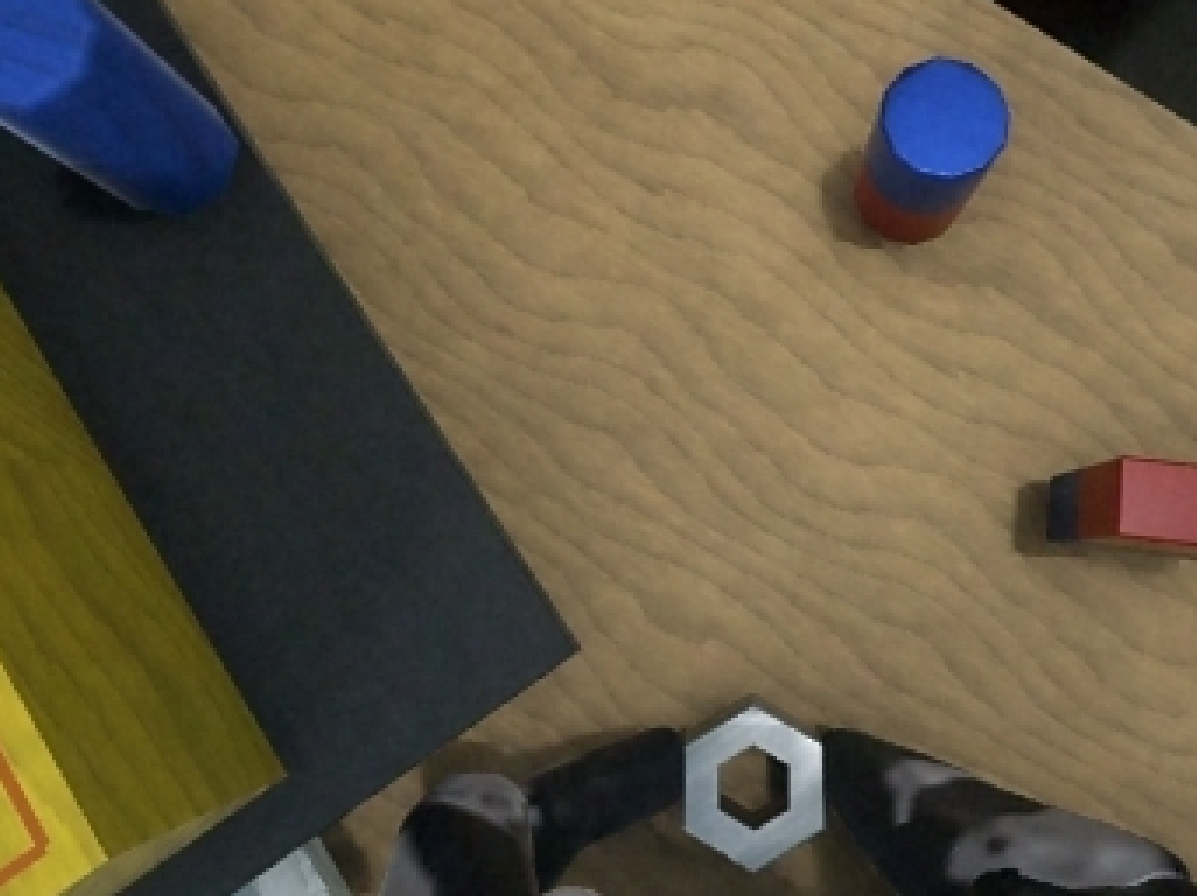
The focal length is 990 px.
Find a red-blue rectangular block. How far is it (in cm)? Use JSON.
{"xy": [1100, 491], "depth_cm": 14.9}
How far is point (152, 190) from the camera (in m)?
0.125
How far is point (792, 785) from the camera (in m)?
0.151
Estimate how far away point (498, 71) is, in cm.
18.8
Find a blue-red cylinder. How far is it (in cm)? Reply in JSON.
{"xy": [960, 138], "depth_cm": 15.2}
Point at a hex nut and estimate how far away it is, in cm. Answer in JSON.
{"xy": [789, 824], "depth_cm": 15.0}
